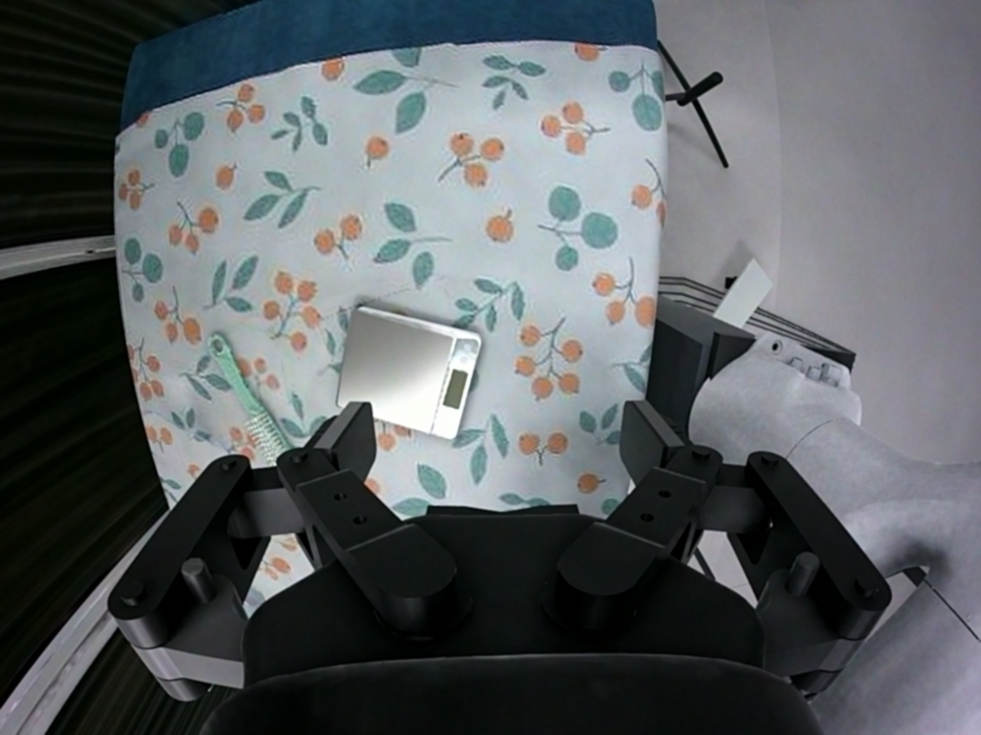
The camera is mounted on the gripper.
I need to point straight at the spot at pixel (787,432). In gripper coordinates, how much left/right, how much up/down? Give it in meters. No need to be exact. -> 0.23 meters right, 0.07 meters down
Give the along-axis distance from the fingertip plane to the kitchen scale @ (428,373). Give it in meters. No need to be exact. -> ~0.23 meters
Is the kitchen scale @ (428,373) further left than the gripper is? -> yes
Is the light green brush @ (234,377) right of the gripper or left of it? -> left
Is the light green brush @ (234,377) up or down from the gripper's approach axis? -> down
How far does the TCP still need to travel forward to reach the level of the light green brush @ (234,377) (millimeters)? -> ~250 millimeters
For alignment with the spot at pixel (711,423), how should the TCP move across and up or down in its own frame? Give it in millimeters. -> 209 millimeters right, 102 millimeters down
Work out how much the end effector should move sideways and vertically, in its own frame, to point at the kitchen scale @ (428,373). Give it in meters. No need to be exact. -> 0.06 meters left, 0.06 meters down
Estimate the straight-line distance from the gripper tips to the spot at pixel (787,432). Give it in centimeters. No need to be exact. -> ~27 centimeters
